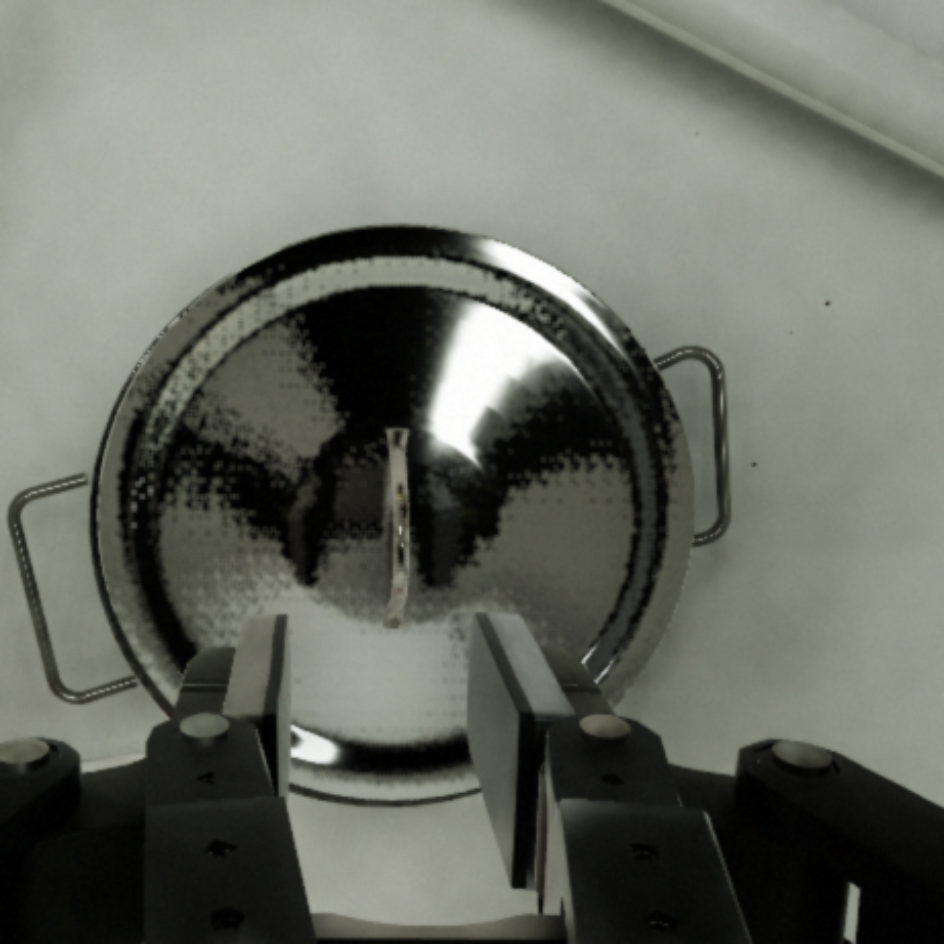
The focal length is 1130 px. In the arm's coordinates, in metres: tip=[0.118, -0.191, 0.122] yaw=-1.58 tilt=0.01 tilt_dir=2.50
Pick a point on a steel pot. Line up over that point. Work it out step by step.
Steel pot: at (111, 687)
Spot straight below the gripper: (371, 612)
Error right in the image ≈ -0.046 m
Error up in the image ≈ -0.017 m
Image right, in the arm's axes = (cos(yaw), sin(yaw)) = (cos(-1.58), sin(-1.58)) = (-0.009, -1.000)
Image up, in the arm's axes = (-sin(yaw), cos(yaw)) = (1.000, -0.009)
Move = error right · image right + error up · image up = -0.046 · (-0.009, -1.000) + (-0.017) · (1.000, -0.009) = (-0.017, 0.046) m
New position = tip + move = (0.118, -0.191) + (-0.017, 0.046) = (0.101, -0.145) m
Distance to move = √((-0.017)² + 0.046²) = 0.049 m
Lined up before moving (within 0.02 m)? 0.049 ≥ 0.02, so no
